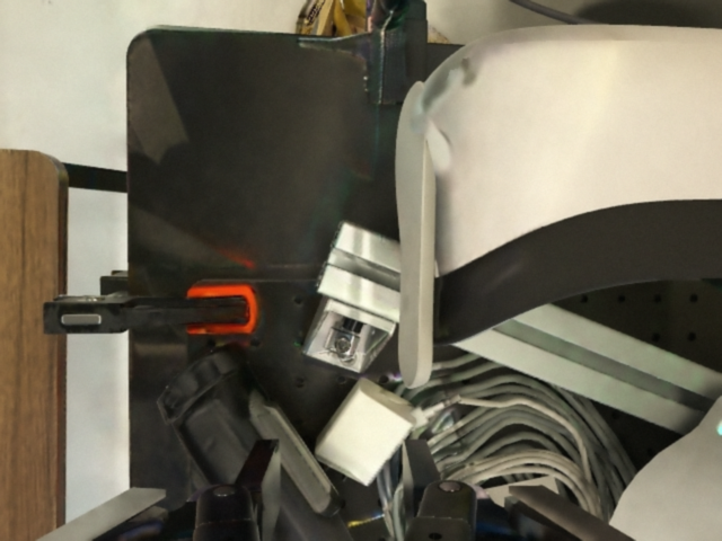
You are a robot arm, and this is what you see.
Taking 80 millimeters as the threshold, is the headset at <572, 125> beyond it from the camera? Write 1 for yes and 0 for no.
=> 1
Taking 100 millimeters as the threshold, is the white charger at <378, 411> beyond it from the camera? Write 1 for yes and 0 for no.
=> 1
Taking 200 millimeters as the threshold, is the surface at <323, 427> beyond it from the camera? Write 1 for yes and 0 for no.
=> 1
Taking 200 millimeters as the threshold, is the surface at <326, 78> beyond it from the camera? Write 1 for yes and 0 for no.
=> 1
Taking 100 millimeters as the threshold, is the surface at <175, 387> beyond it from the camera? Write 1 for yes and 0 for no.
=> 1
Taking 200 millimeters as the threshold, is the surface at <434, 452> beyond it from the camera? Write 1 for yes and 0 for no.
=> 1
